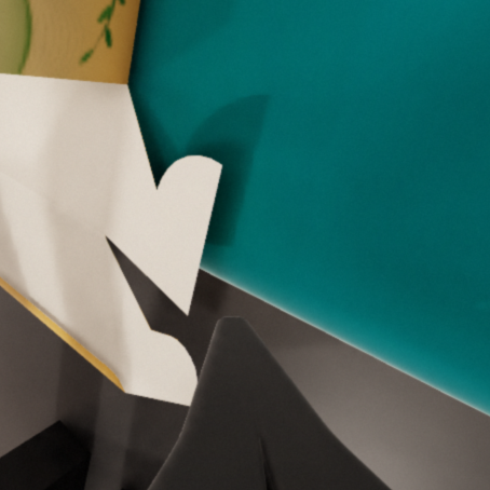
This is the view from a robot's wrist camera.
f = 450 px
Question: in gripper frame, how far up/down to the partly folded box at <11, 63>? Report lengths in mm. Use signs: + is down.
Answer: -33

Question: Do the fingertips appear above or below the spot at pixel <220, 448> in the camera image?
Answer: above

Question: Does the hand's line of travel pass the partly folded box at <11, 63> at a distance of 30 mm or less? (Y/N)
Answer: N

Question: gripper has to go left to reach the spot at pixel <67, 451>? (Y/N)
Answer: Y

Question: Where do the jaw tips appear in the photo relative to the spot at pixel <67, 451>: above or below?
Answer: above

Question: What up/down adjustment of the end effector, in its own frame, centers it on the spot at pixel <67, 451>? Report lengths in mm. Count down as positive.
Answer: +347

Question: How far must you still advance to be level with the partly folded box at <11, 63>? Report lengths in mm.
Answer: 88

